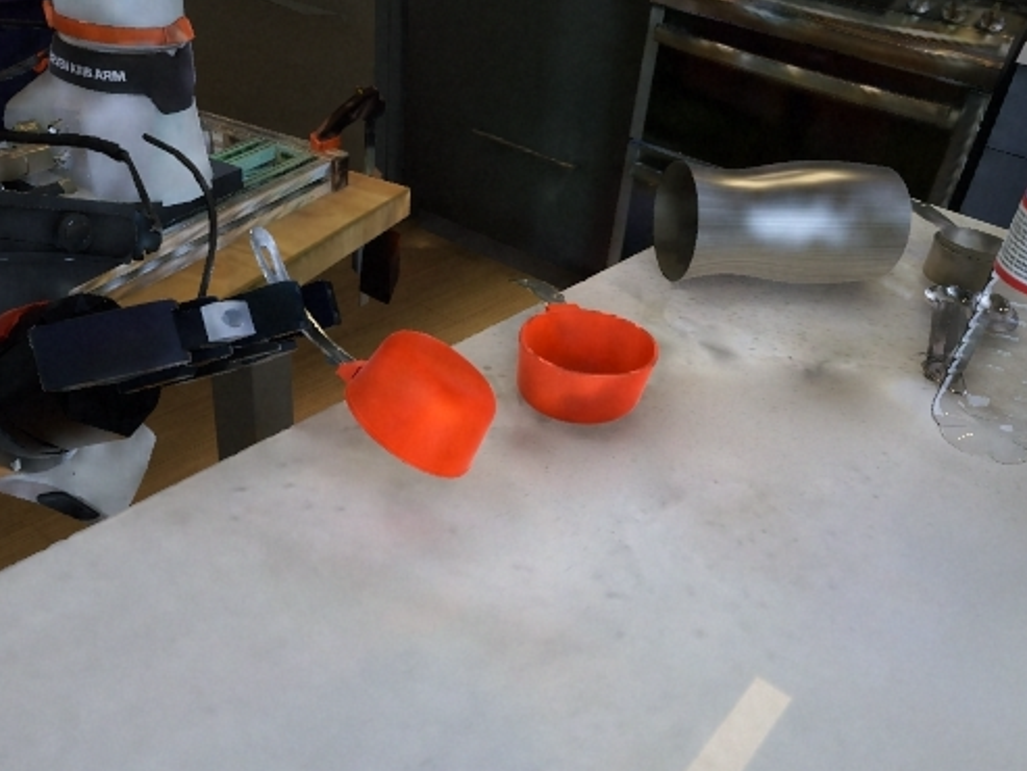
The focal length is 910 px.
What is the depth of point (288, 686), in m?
0.324
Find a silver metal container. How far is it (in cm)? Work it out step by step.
Pixel: (867, 203)
Edge pixels: (652, 219), (910, 223)
Apparent span = sqrt((910 - 652)^2 + (223 - 219)^2) = 258 px
True span: about 17.5 cm
Depth = focal length * true span / apparent span = 910 * 17.5 / 258 = 61.7 cm
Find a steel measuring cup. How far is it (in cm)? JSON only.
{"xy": [984, 242], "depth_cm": 70.3}
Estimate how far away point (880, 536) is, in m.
0.436
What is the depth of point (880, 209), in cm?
61.1
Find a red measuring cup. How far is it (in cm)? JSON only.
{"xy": [453, 415], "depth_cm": 36.4}
